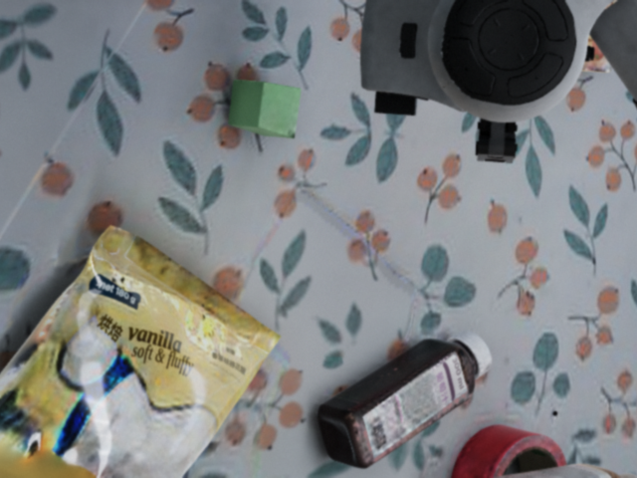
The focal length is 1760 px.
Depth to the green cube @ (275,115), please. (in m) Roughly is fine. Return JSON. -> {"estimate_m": 1.3}
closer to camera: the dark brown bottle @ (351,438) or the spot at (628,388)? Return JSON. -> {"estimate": "dark brown bottle @ (351,438)"}
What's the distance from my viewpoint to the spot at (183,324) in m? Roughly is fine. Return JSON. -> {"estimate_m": 1.3}
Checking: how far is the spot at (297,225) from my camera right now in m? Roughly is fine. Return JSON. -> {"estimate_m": 1.4}
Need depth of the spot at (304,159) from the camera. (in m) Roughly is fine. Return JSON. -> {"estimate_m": 1.4}
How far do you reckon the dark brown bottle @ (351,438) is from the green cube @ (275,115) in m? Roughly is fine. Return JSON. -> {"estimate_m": 0.3}
